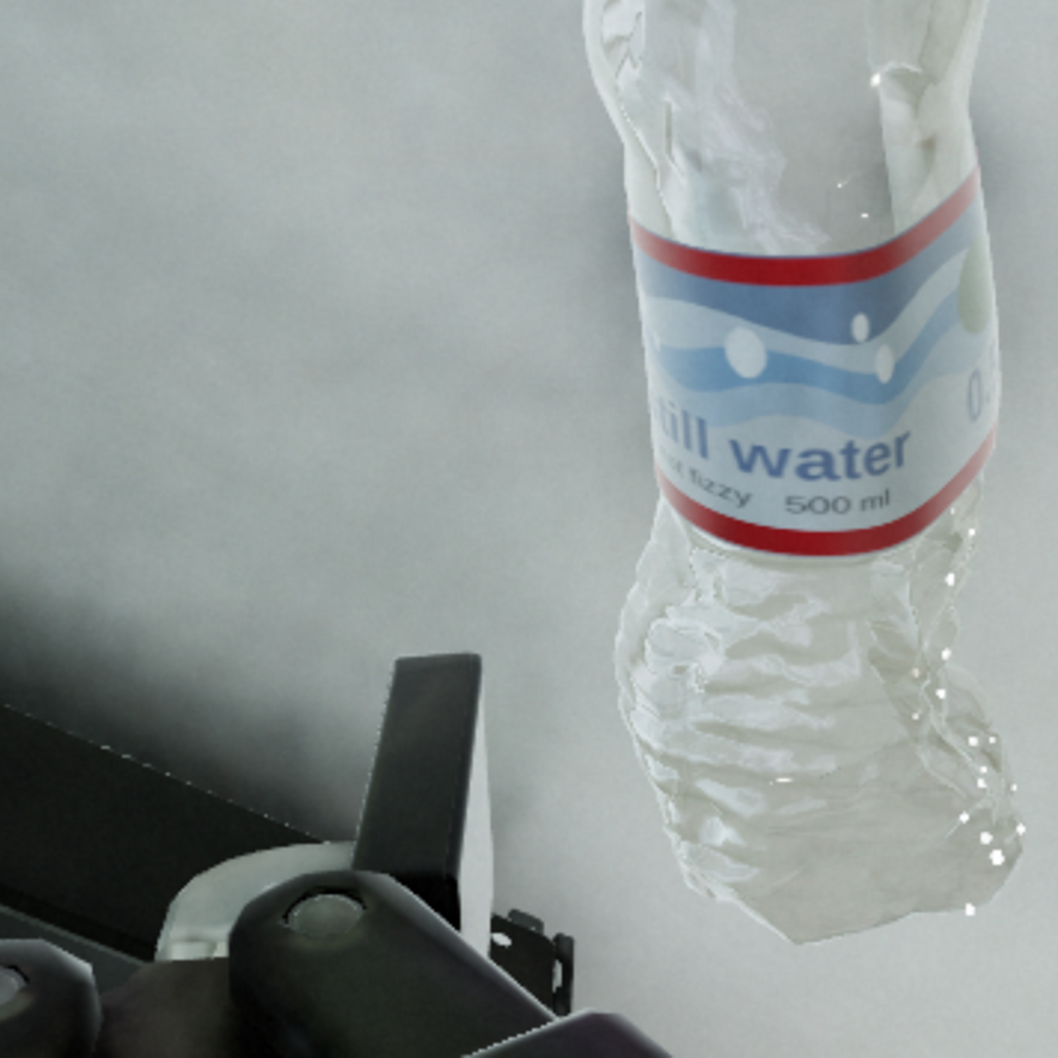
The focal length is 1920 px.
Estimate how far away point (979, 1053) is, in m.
0.340
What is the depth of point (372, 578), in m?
0.283
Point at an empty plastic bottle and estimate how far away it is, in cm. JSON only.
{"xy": [774, 661], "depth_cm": 22.7}
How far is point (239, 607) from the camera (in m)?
0.284
